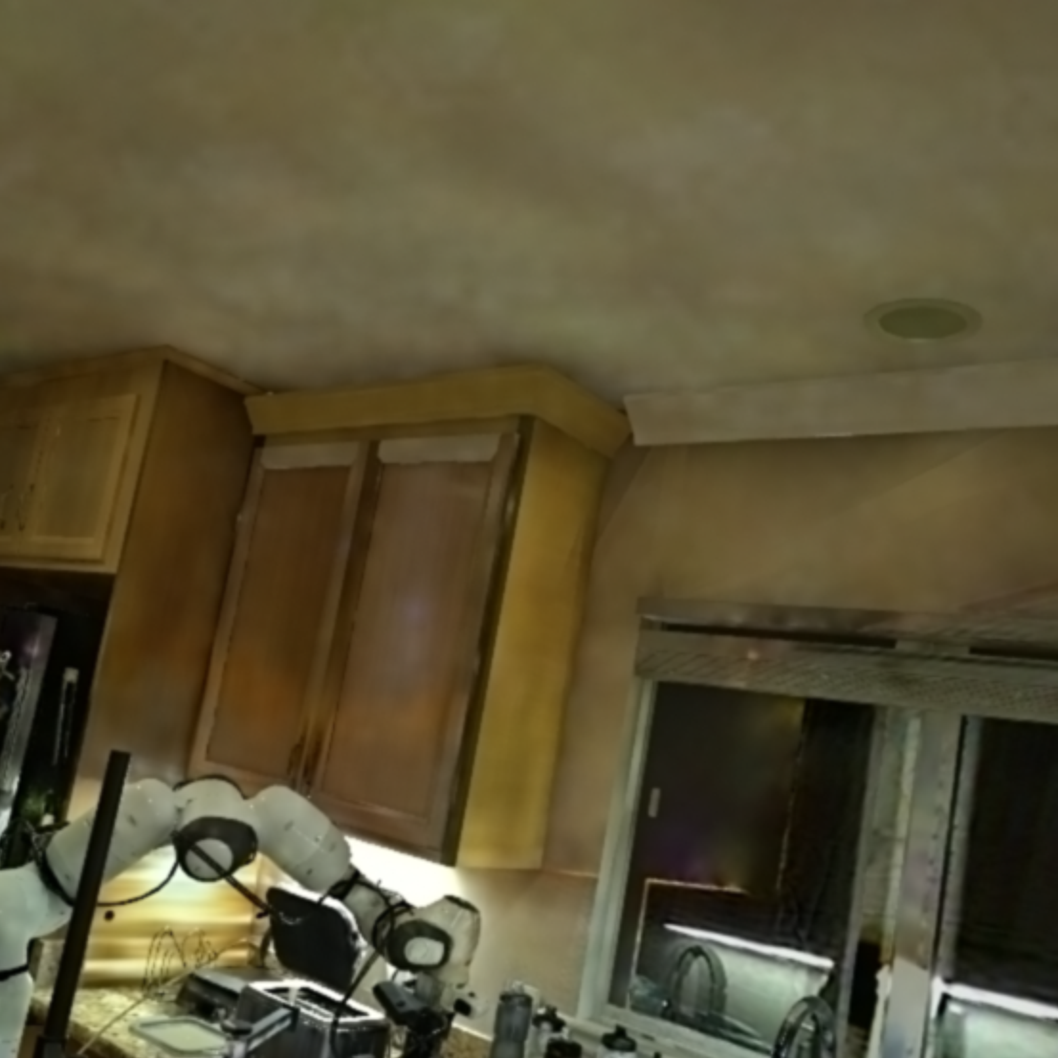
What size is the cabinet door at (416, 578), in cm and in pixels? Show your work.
True size ≈ 86.0 cm
Opposite edges: (371, 831), (442, 436)
Apparent size = sqrt((442 - 371)^2 + (831 - 436)^2) = 401 px
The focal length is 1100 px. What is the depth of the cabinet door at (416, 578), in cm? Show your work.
Distance = focal length * true size / apparent size = 1100 * 86.0 / 401 = 235.9 cm
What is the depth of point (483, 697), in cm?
222.2
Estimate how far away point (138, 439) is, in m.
2.728
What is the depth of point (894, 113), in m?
1.298
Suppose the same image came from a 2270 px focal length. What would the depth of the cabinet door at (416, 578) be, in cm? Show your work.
Distance = focal length * true size / apparent size = 2270 * 86.0 / 401 = 486.8 cm
